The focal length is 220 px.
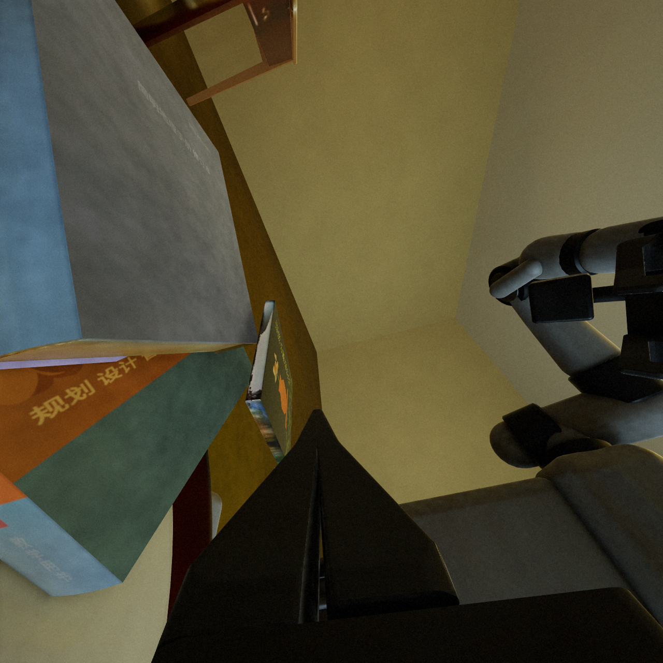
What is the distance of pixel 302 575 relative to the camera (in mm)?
35

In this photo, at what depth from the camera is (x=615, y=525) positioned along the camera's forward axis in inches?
9.87

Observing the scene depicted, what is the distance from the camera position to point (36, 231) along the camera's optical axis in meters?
0.066

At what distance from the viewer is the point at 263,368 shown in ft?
0.468

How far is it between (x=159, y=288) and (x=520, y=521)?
0.458 metres

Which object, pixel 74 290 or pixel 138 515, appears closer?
pixel 74 290

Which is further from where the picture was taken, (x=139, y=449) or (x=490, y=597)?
(x=490, y=597)

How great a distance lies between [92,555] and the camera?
89 millimetres

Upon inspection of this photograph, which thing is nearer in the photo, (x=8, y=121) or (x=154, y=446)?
(x=8, y=121)

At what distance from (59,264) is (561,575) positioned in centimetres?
48.7

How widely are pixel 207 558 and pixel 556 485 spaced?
46.2cm

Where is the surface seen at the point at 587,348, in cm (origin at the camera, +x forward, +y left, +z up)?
(36.5, -42.3, -2.9)

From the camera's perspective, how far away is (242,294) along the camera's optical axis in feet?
0.608

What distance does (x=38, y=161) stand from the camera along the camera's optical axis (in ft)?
0.226

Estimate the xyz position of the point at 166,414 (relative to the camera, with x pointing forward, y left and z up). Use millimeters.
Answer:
(135, 101, -51)

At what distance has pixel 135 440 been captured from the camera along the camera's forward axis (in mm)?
115

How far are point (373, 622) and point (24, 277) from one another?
11.6 centimetres

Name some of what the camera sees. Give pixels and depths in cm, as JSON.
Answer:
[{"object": "small dark green book", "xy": [270, 393], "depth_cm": 15.3}]
